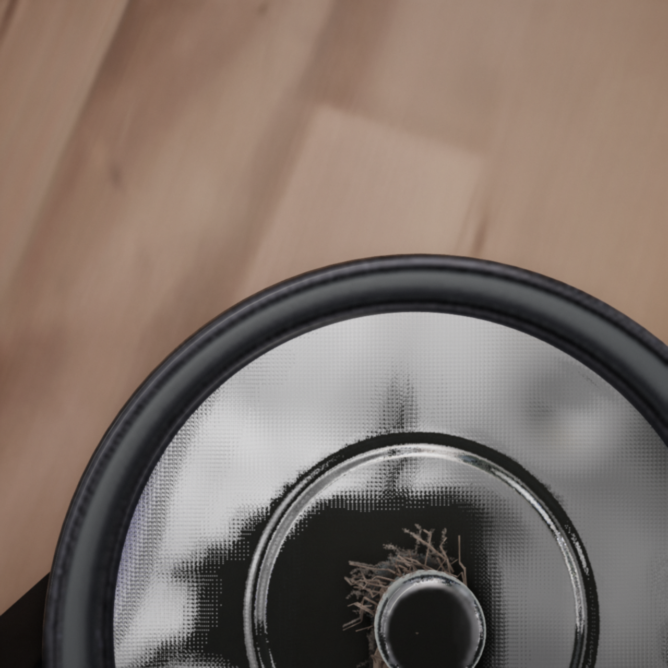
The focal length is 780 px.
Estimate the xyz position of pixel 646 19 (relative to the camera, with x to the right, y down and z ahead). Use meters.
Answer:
(0.075, -0.075, 0.187)

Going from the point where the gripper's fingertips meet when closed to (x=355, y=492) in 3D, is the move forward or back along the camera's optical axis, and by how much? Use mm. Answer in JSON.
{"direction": "back", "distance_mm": 25}

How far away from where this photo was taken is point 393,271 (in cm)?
8.3

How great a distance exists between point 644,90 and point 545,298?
0.408ft

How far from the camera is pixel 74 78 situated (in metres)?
0.18

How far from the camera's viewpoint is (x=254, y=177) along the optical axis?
180mm

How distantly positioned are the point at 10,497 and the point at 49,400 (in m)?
0.02

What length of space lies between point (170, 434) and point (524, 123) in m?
0.13

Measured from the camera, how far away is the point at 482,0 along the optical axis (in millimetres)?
187

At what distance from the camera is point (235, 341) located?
8.6cm

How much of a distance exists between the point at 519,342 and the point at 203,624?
4.7cm

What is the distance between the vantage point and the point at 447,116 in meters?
0.18

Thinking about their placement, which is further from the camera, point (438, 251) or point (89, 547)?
point (438, 251)

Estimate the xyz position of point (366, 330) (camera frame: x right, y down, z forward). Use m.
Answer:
(0.004, 0.000, 0.090)

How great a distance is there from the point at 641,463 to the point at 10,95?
0.532 ft

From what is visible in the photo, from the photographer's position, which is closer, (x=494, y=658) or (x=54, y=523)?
(x=494, y=658)

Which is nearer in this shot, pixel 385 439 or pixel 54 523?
pixel 385 439

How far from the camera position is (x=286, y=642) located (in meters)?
0.08

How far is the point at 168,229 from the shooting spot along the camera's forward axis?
0.18 metres

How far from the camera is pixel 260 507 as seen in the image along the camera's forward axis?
0.09 meters

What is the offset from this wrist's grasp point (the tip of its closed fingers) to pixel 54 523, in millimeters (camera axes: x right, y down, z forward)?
(-69, 8, 56)

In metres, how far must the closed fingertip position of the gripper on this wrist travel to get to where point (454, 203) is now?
0.09

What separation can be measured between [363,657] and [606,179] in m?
0.13

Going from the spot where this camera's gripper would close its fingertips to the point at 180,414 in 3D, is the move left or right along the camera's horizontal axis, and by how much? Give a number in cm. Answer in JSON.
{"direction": "left", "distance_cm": 2.6}

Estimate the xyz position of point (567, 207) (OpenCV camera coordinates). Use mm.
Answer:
(53, -29, 179)
